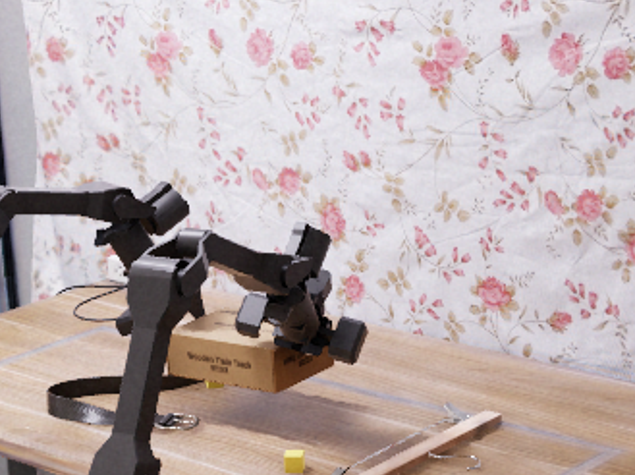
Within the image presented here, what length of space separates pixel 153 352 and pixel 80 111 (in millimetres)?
1369

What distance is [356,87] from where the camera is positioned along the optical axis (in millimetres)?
3487

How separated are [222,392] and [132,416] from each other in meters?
0.656

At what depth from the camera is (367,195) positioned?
138.82 inches

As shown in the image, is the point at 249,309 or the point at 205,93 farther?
the point at 205,93

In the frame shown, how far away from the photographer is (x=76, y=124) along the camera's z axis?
3949mm

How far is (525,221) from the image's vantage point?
131.18 inches

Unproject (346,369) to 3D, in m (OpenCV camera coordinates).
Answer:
(0.046, 0.210, 3.359)

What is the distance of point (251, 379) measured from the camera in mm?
3071

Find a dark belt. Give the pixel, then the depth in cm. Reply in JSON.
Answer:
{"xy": [62, 404], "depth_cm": 319.2}

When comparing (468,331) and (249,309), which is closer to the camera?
(249,309)

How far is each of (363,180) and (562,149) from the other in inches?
15.72

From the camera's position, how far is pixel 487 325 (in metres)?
3.426

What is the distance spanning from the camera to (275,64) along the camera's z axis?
358.4 centimetres

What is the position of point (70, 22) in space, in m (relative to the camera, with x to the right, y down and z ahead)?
(-0.454, -0.395, 3.880)

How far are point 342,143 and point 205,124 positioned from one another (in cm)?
30.9

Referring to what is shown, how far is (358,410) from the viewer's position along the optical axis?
317.7 cm

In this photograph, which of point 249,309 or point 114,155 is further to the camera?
point 114,155

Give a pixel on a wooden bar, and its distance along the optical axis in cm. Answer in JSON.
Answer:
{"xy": [419, 452], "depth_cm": 295.6}
